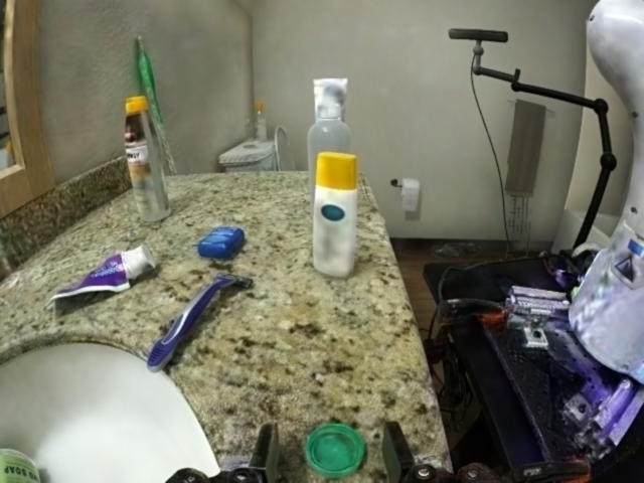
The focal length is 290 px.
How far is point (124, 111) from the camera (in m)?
0.540
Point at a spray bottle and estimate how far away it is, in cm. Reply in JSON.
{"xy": [146, 167], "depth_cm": 36.9}
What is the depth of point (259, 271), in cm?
29.4
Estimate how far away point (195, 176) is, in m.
0.643
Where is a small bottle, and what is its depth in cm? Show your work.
Pixel: (338, 246)
Opposite edges: (314, 230), (356, 231)
Size in the image = sqrt((356 - 314)^2 + (231 - 230)^2) = 42 px
Actual size: about 4.0 cm
Distance from the camera = focal length * actual size / size in the image = 290 * 4.0 / 42 = 27.6 cm
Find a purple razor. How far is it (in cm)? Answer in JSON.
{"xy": [188, 312], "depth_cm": 20.6}
